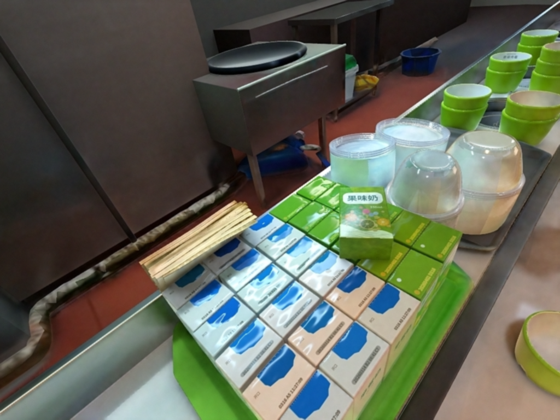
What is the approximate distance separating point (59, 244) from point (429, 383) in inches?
63.34

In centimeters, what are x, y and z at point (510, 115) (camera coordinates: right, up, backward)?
(55.9, 23.0, -68.9)

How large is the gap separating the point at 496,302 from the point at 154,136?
152.6 centimetres

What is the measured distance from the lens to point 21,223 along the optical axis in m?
1.23

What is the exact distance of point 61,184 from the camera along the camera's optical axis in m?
1.28

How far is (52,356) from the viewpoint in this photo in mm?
1258

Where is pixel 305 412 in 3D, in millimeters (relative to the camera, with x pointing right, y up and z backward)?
(23, -183, -257)

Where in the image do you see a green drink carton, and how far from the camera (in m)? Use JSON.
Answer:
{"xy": [293, 202], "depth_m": 0.489}

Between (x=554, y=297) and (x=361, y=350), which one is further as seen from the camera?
(x=554, y=297)

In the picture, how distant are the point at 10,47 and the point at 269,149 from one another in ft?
4.72

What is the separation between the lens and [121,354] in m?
0.40

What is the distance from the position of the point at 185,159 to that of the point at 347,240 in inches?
58.23

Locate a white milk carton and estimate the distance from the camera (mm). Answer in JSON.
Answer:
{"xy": [186, 314], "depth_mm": 351}

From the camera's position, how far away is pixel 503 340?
0.48 metres

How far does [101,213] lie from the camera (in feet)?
4.74

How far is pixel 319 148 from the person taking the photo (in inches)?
78.02

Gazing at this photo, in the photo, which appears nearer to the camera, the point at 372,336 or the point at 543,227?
the point at 372,336

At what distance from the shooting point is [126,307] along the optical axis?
1.41m

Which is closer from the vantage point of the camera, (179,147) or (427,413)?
(427,413)
